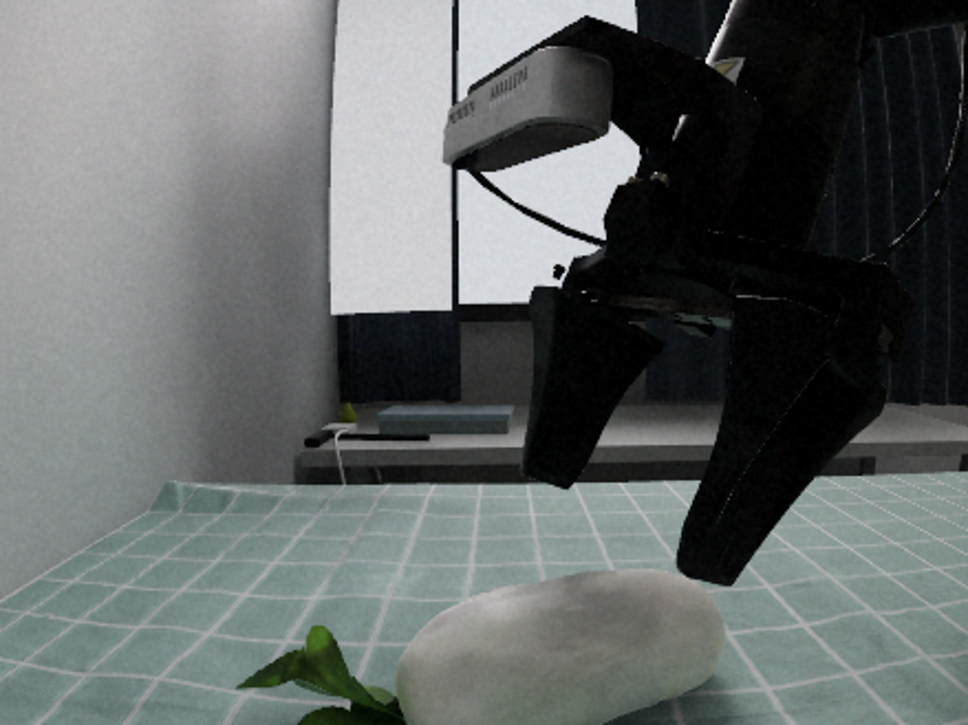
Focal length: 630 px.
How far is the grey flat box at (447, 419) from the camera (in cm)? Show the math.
Real size ~ 20.5 cm
Edges: (377, 419), (511, 419)
Size in pixels = 511 - 377 = 134 px
Distance from the camera = focal length * real size / size in pixels = 630 * 20.5 / 134 = 96.4 cm
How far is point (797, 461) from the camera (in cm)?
16.2
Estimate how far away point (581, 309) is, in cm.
22.6
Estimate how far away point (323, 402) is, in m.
0.992
